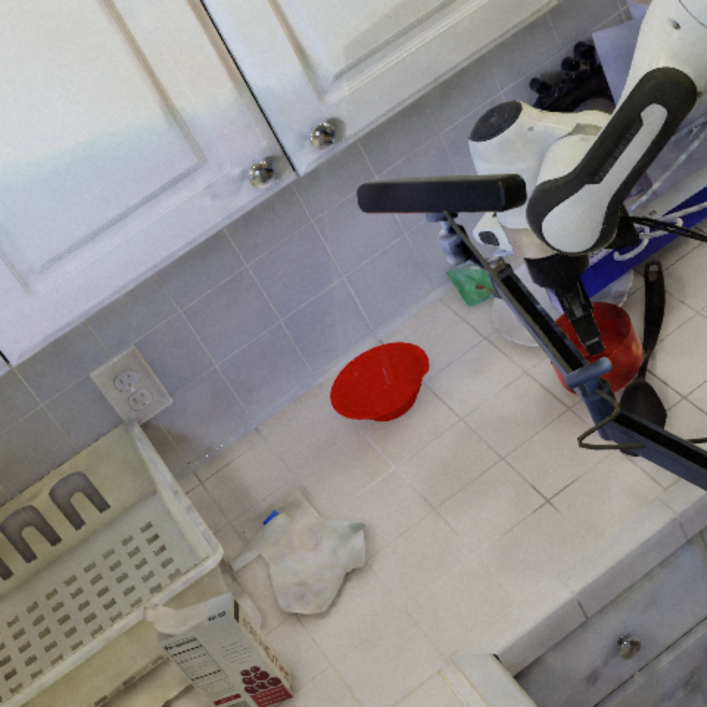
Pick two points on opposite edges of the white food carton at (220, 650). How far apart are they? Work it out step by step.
Physical span ≈ 10.2 cm
Edges: (186, 677), (254, 624)
Apparent span = √((254 - 186)² + (677 - 624)²) = 86 px
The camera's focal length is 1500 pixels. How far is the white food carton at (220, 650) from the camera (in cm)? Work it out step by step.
Distance = focal length · physical span / apparent span = 1500 · 10.2 / 86 = 177.9 cm
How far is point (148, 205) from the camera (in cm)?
163.1
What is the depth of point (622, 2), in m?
2.203
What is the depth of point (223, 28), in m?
1.582
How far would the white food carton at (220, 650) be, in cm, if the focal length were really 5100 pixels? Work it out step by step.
Distance = focal length · physical span / apparent span = 5100 · 10.2 / 86 = 604.9 cm
